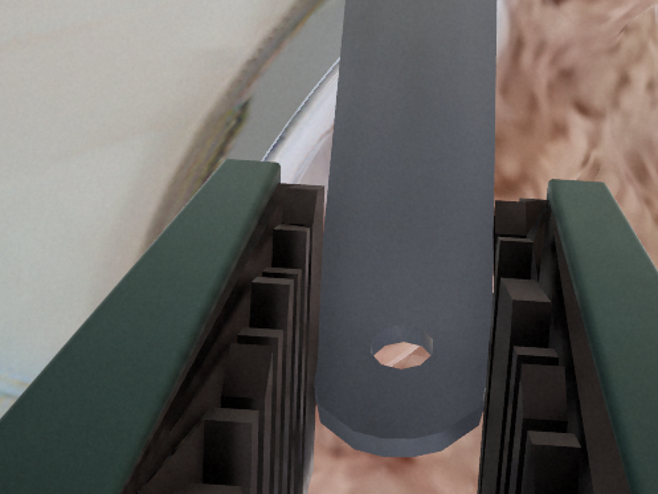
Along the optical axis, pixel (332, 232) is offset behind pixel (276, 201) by two centimetres.
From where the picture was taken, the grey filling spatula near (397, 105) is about eleven centimetres away.
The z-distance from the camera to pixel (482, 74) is twelve centimetres.
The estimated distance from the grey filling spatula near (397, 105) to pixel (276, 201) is four centimetres.
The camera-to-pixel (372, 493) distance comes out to twenty-seven centimetres.
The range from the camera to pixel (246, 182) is seven centimetres.
